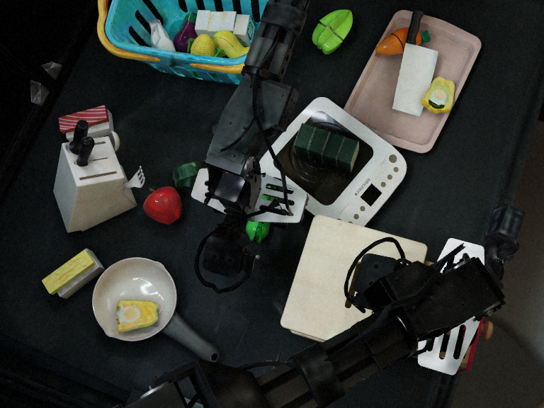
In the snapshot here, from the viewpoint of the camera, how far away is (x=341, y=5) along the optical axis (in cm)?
98.0

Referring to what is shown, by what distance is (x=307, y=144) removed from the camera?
837 millimetres

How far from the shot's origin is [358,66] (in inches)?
37.12

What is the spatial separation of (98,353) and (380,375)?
40.3 cm

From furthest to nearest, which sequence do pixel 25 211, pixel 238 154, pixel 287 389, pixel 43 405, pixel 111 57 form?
pixel 111 57 → pixel 25 211 → pixel 43 405 → pixel 238 154 → pixel 287 389

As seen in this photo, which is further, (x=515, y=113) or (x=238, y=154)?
(x=515, y=113)

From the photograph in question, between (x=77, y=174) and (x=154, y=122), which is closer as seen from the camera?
(x=77, y=174)

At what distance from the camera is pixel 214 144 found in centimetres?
65.2

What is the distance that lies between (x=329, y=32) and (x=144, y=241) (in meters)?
0.43

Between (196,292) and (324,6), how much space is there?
514 mm

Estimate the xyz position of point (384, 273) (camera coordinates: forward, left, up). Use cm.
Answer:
(64.4, -12.4, -7.6)

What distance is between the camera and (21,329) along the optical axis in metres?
0.89

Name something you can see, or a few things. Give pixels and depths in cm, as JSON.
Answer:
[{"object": "blue basket", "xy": [175, 63], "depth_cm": 85.3}, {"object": "green toy food", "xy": [339, 27], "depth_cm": 93.0}]

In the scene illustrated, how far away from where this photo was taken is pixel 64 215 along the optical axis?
35.33 inches

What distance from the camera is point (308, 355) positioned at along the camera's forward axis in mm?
448

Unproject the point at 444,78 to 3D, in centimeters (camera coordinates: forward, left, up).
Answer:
(89.7, -26.5, 19.2)

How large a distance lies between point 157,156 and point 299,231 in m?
0.26

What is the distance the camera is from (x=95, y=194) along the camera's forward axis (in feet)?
2.74
